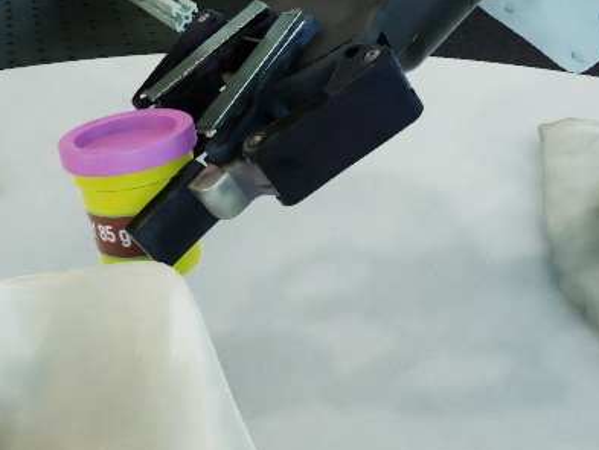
Query: Along the camera's depth axis, how much farther is the spot at pixel (514, 144) than the spot at pixel (522, 293)?
Result: Something like 15 cm.
Query: depth check: the spot at pixel (5, 258) beyond the spot at pixel (390, 89)?
Result: yep
Query: Length of the straight line joining the spot at pixel (419, 49) and the spot at pixel (557, 171)?
Result: About 20 cm apart.
